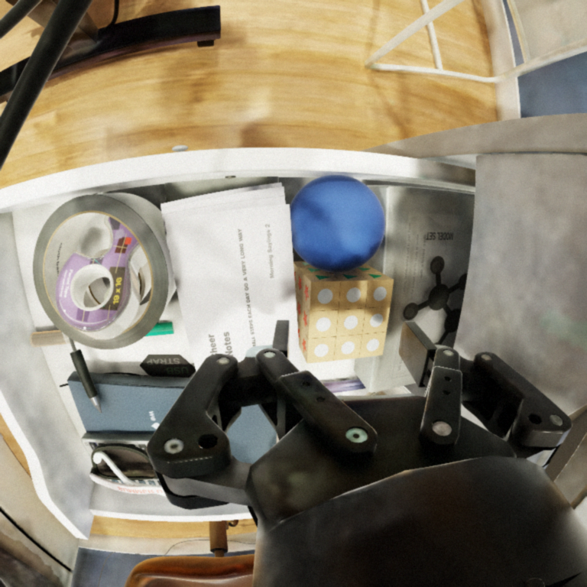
Operator: Check which of the blue ball at (345,205) and the black pen at (89,390) is farther from the camera.
Robot: the black pen
Operator: Check which of the purple tape dispenser at (69,309) and the folded black sunglasses at (118,457) is farther from the camera.
Robot: the folded black sunglasses
Operator: Check which of pixel (120,174) and pixel (147,102) is farther from the camera.
Robot: pixel (147,102)
